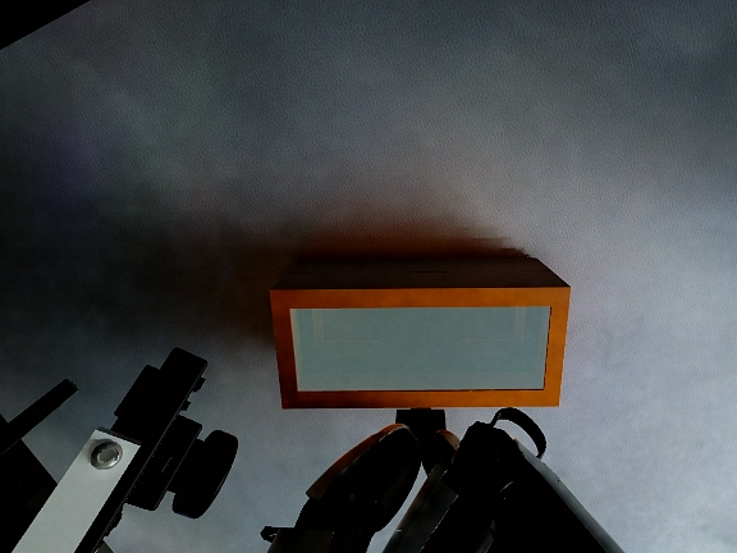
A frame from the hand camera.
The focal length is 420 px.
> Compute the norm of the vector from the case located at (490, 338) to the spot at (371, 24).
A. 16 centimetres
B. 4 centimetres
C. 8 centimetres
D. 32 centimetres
A
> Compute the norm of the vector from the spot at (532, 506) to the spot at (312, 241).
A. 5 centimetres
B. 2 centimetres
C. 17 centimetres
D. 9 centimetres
C
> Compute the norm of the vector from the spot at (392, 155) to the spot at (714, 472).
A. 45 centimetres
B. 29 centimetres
B
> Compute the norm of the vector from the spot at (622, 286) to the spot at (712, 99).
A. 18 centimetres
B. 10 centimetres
B
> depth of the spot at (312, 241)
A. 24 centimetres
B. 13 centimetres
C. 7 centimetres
A
